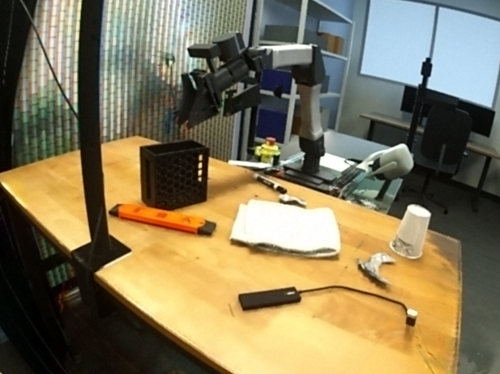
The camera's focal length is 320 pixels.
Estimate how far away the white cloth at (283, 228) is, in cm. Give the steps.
Real size ≈ 21.6 cm
Opposite edges: (234, 223), (339, 235)
Apparent size = sqrt((339 - 234)^2 + (235 - 223)^2) = 106 px
Depth = focal length * real size / apparent size = 320 * 21.6 / 106 = 65.2 cm
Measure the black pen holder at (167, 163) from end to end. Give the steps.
Real size ≈ 15.6 cm
Opposite edges: (173, 140), (176, 209)
Apparent size = sqrt((176 - 173)^2 + (209 - 140)^2) = 69 px
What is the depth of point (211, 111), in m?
0.702
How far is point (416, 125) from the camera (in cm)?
123.0
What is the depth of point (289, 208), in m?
0.746
